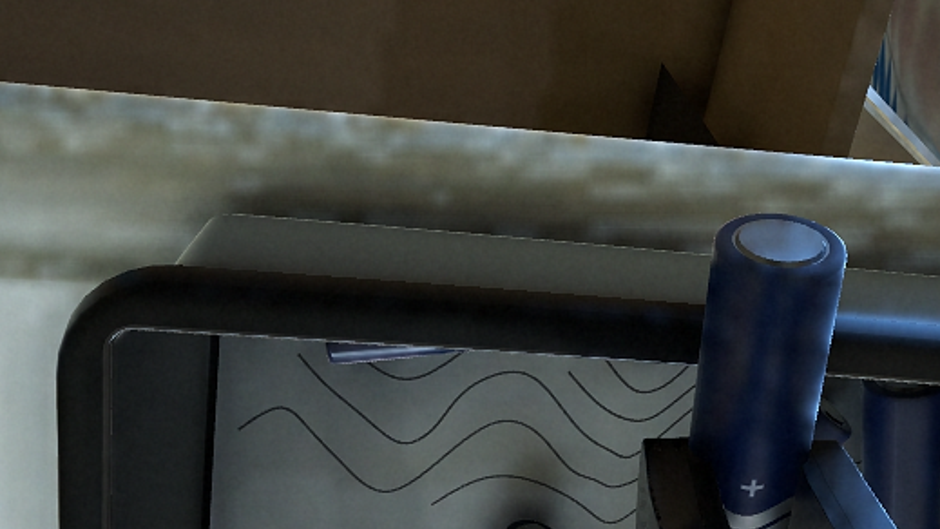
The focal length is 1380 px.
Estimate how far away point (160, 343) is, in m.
0.186
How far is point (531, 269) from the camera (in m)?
0.204
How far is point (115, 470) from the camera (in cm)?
17.6
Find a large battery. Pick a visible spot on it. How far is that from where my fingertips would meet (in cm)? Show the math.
Where the fingertips would meet: at (733, 514), depth ≈ 17.1 cm
Large battery: at (761, 272), depth ≈ 14.1 cm
Forward = object depth − fingertip depth = 14.1 − 17.1 = -3.0 cm
Right of the fingertips ≈ -0.1 cm
Down from the fingertips ≈ -2.8 cm
Total distance = √(forward² + right² + down²) = √((-3.0)² + (-0.1)² + (-2.8)²) = 4.1 cm
